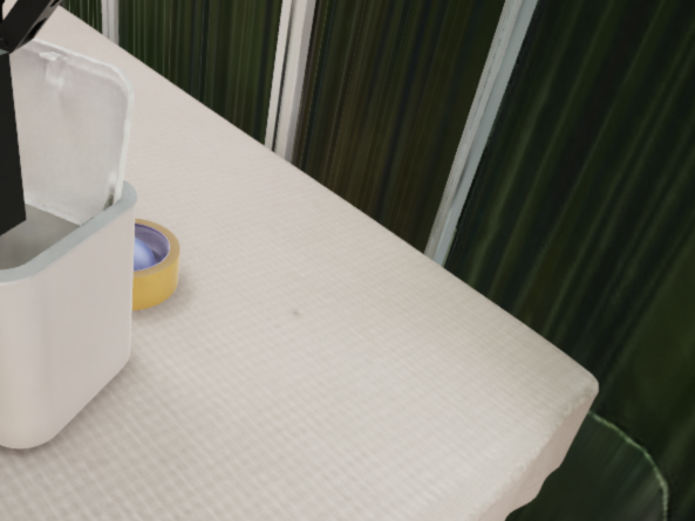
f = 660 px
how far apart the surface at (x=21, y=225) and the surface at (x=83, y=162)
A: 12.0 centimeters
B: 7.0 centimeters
A: 12.0 centimeters
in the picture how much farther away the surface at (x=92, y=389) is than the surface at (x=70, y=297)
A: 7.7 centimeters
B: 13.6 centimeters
A: 7.7 centimeters
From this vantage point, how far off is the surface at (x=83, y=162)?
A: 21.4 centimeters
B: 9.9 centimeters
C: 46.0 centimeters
C: 46.0 centimeters
